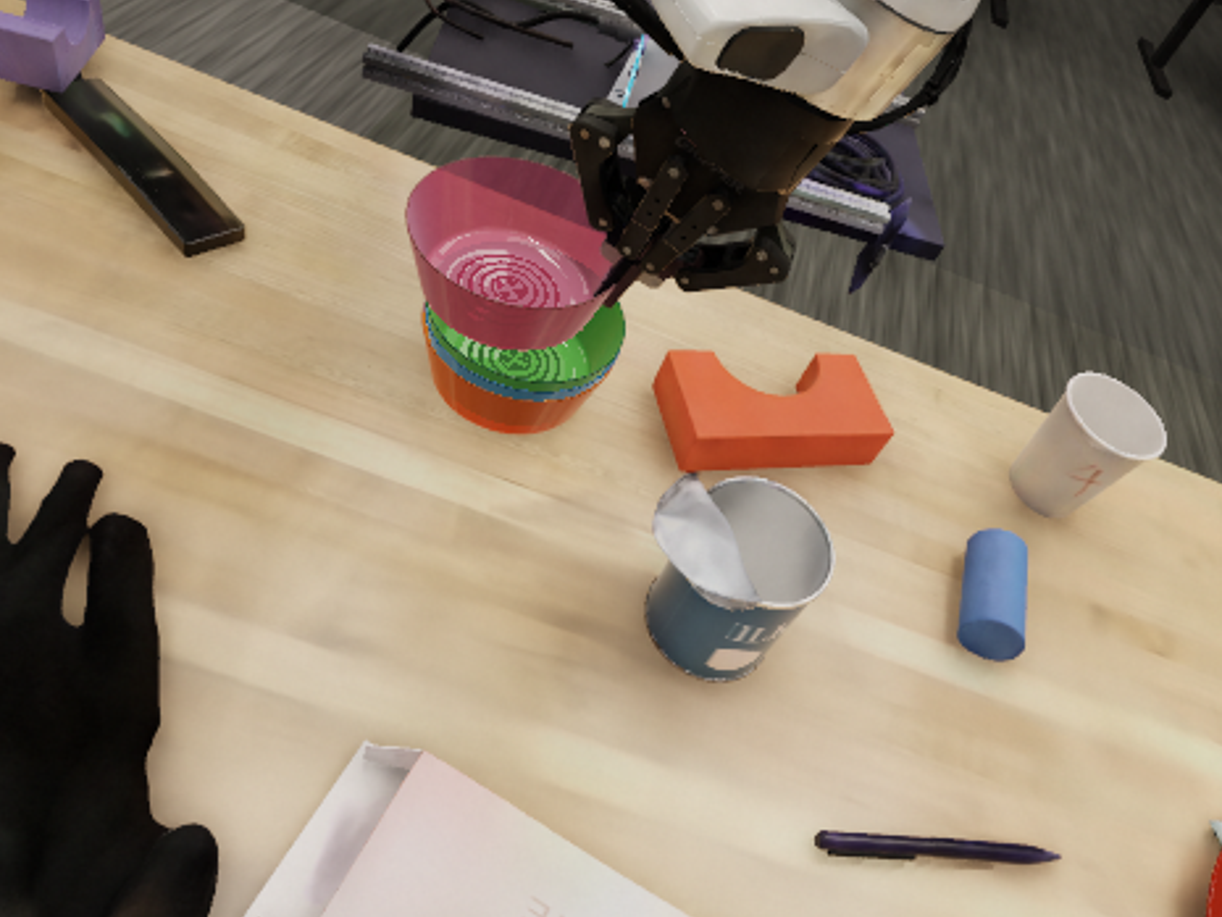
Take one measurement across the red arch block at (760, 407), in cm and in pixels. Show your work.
Real size ≈ 15.7 cm
Edge pixels: (659, 411), (879, 403)
Apparent size = √((879 − 659)² + (411 − 403)²) = 220 px
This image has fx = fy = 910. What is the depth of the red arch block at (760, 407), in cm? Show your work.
Distance = focal length × real size ÷ apparent size = 910 × 15.7 ÷ 220 = 64.9 cm
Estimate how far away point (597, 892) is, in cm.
37.5
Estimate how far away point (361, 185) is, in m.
0.664
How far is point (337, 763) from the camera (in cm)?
40.5
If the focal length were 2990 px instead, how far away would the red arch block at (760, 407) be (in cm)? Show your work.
Distance = focal length × real size ÷ apparent size = 2990 × 15.7 ÷ 220 = 213.4 cm
